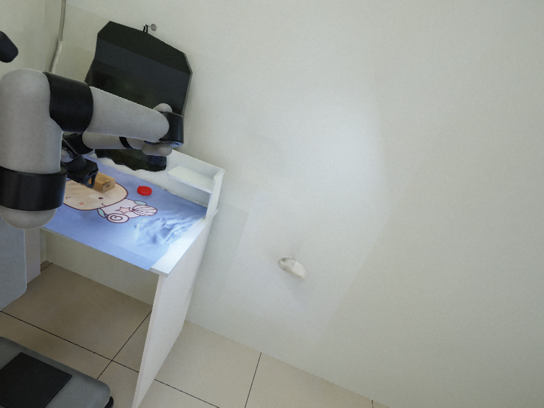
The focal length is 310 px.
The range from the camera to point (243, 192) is 1.26 m.
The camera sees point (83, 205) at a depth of 0.99 m.
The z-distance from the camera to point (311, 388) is 1.51 m.
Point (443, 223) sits 1.14 m from the camera.
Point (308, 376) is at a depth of 1.56 m.
